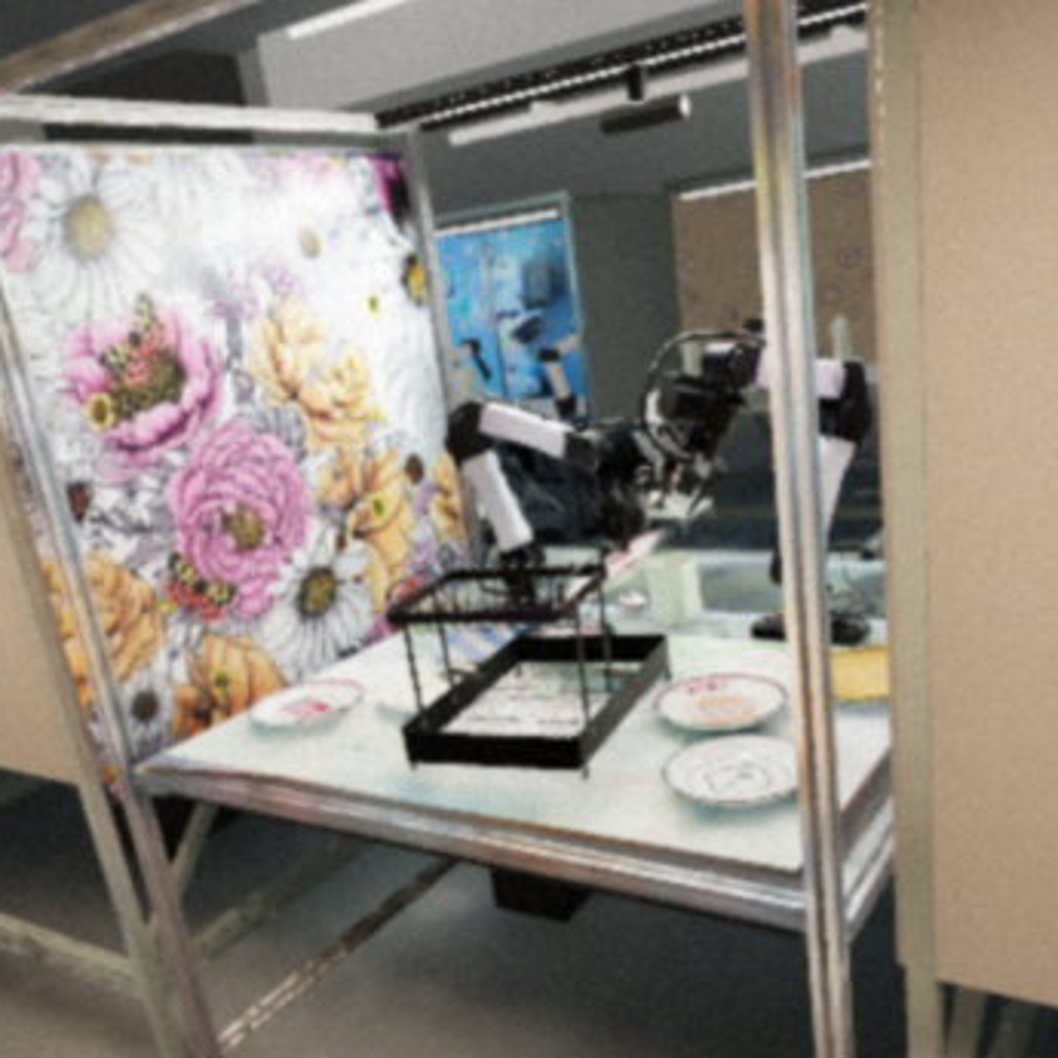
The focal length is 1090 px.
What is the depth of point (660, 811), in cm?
137.8
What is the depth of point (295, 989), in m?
2.19
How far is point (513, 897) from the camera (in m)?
2.63
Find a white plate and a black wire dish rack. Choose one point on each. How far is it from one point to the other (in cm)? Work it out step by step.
White plate: at (305, 713), depth ≈ 187.0 cm
Black wire dish rack: at (424, 749), depth ≈ 155.6 cm
Gap across the image ≈ 24.3 cm
Depth gap = 187.0 − 155.6 = 31.4 cm
Straight-line distance = √(gap across the image² + depth gap²) = √(24.3² + 31.4²) = 39.7 cm
